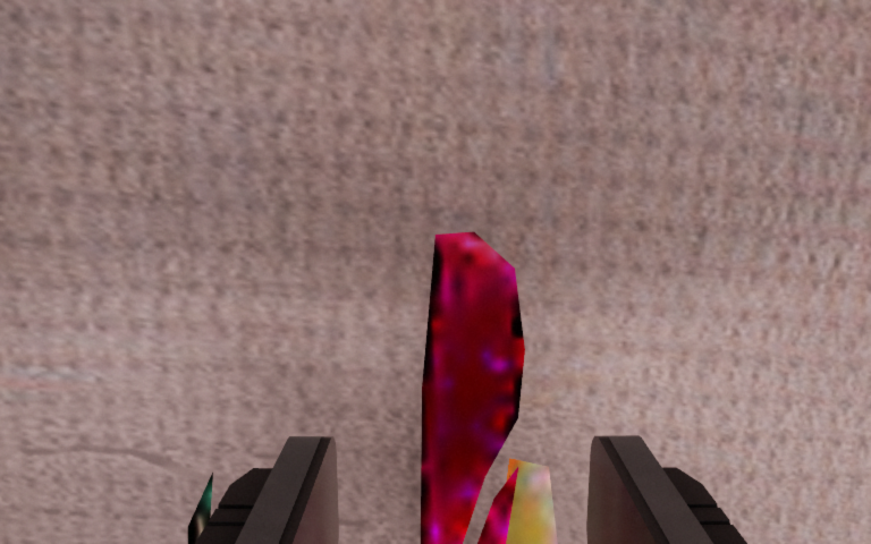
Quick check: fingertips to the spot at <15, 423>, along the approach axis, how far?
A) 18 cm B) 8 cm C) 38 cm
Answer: B)
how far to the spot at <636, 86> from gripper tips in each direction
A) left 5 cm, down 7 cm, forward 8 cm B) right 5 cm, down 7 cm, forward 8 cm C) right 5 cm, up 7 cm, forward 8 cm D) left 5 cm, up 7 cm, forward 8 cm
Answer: C)
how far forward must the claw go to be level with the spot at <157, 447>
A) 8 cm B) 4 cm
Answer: A)
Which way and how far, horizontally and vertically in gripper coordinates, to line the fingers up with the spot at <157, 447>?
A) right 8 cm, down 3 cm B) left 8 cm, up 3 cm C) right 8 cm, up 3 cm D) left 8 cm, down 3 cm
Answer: D)
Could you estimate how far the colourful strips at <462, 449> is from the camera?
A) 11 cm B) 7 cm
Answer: A)
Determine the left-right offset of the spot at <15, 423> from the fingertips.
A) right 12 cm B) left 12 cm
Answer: B)
